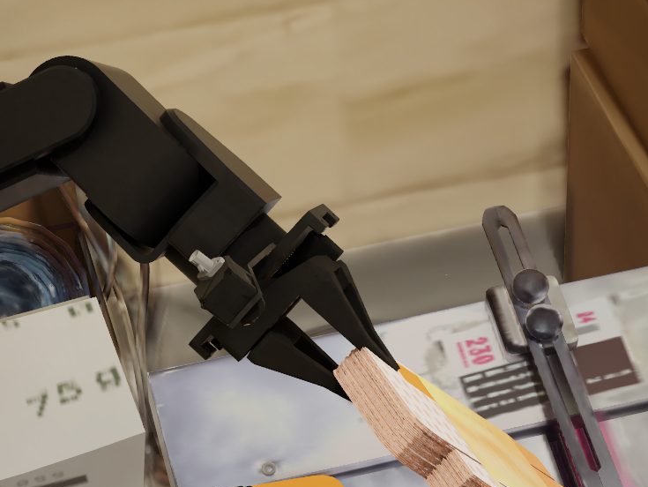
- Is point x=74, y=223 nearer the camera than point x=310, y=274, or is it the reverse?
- point x=310, y=274
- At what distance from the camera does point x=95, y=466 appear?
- 2.48 meters
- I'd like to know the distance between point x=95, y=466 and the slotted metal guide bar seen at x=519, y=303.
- 0.90 meters
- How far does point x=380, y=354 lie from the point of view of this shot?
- 1.32 meters
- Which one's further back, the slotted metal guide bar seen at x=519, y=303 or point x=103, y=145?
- the slotted metal guide bar seen at x=519, y=303
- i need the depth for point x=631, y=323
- 1.69 meters
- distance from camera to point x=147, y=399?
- 2.75 meters
